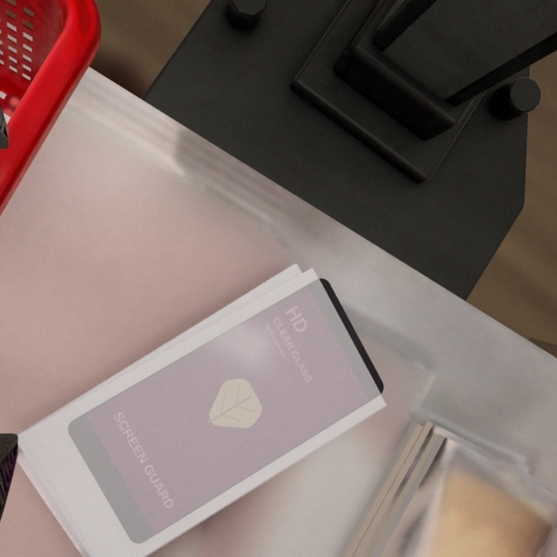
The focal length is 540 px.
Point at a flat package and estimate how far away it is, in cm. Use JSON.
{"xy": [225, 384], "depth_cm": 28.9}
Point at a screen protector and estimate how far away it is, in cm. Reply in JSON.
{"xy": [332, 298], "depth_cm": 29.9}
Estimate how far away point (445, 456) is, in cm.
30.5
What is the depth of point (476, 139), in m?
0.844
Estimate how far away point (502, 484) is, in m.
0.310
